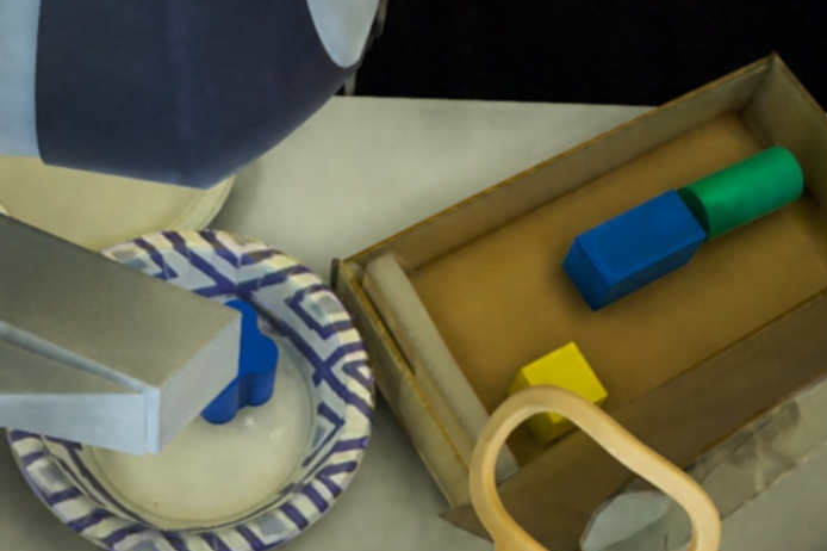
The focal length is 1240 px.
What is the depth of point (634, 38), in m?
1.62
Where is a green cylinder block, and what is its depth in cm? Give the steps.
Pixel: (765, 178)
Endpoints: (731, 165), (756, 218)
Span in pixels = √((756 - 731)² + (218 - 165)²) = 59 px
Real span ≈ 2.9 cm
Distance from the camera = focal length · real span / span in pixels = 1240 · 2.9 / 59 = 60.9 cm
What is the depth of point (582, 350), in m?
0.59
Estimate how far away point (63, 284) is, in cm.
29.6
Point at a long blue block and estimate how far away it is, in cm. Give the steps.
Pixel: (635, 248)
Endpoints: (572, 281), (694, 217)
Span in pixels = √((694 - 572)² + (281 - 217)²) = 138 px
Real span ≈ 6.5 cm
Distance from the camera = focal length · real span / span in pixels = 1240 · 6.5 / 138 = 58.4 cm
